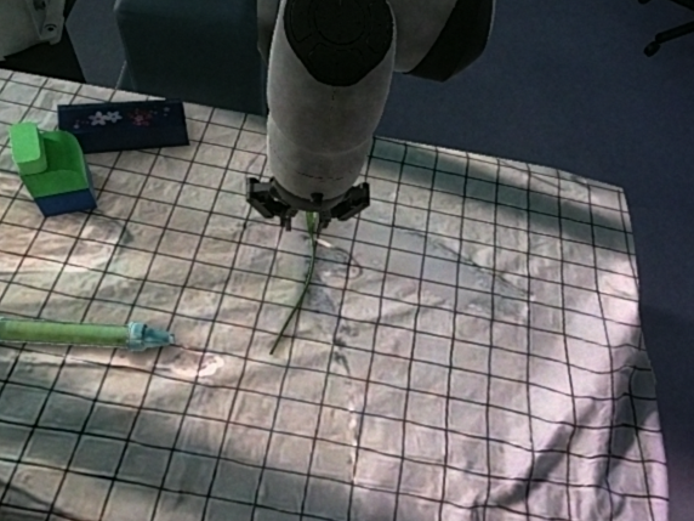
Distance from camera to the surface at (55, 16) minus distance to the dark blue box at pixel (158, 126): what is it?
13 cm
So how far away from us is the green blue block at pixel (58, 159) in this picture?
64 cm
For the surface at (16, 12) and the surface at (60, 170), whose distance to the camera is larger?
The surface at (16, 12)
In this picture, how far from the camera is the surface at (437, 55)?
43 cm
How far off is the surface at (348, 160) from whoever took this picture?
45 cm
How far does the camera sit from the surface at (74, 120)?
72 cm
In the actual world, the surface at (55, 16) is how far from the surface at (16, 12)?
8 cm
